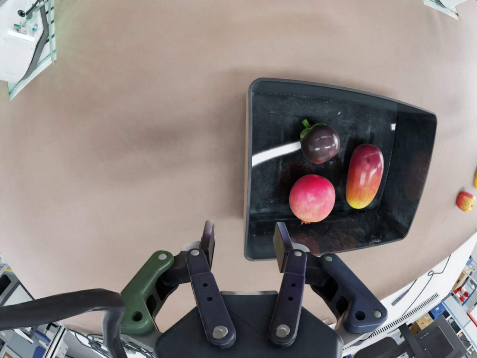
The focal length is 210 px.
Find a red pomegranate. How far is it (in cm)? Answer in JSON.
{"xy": [312, 189], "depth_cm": 29.0}
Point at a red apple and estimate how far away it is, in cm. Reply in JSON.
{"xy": [464, 204], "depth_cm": 37.2}
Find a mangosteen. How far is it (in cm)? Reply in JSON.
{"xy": [326, 138], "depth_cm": 26.6}
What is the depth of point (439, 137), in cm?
33.5
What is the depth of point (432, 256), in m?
0.50
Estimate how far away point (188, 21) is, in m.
0.25
